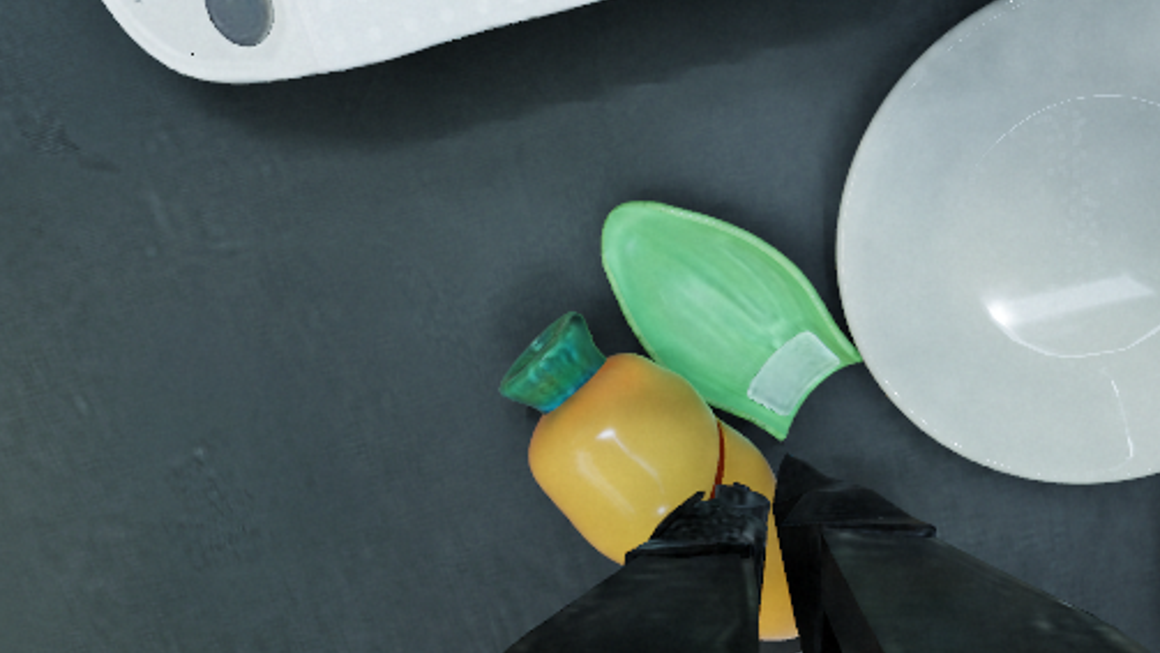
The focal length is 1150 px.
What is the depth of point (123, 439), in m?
0.253
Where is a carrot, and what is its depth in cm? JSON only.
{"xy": [633, 441], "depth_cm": 21.2}
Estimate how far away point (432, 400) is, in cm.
24.8
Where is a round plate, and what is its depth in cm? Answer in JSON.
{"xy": [1117, 125], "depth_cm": 22.0}
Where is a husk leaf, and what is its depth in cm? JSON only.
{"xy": [732, 321], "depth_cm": 23.7}
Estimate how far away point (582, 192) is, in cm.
23.1
